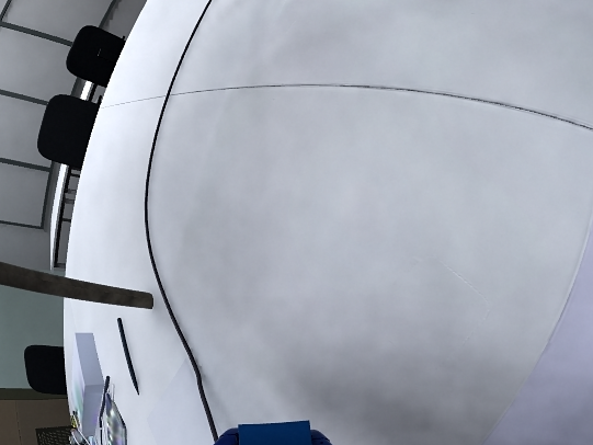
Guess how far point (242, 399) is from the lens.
21.4 cm
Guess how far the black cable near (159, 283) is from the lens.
32.7 cm
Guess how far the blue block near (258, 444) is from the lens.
10.2 cm
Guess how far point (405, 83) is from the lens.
16.1 cm
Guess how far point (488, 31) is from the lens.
12.5 cm
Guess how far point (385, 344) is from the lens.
14.8 cm
